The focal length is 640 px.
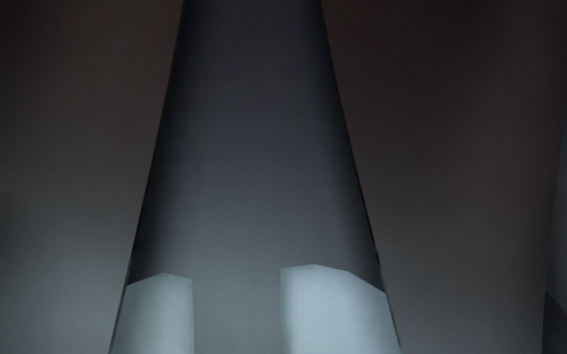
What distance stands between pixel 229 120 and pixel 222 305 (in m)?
0.027

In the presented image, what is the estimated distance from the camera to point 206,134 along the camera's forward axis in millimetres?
95

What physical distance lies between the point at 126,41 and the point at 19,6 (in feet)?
0.052

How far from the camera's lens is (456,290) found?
0.262 ft

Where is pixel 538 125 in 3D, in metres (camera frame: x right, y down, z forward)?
(0.034, -0.007, 0.086)

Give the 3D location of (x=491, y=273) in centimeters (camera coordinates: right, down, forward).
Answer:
(2.6, 1.2, 8.1)

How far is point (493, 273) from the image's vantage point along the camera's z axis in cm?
8.1

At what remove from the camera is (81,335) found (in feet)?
0.254

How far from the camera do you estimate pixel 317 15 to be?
3.96 inches

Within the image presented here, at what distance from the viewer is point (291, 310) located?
93 millimetres

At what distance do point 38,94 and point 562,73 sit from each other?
7.1 cm

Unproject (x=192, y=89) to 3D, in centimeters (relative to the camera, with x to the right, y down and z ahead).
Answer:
(-1.4, -1.3, 9.7)

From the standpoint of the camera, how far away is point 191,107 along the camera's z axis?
3.78 inches

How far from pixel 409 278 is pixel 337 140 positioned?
0.083 feet

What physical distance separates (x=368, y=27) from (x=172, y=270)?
4.4 centimetres

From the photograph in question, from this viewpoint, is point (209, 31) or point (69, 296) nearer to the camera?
point (69, 296)

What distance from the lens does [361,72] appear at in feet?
0.288

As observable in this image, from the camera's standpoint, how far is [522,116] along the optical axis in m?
0.087

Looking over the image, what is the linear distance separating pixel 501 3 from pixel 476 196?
0.095 feet
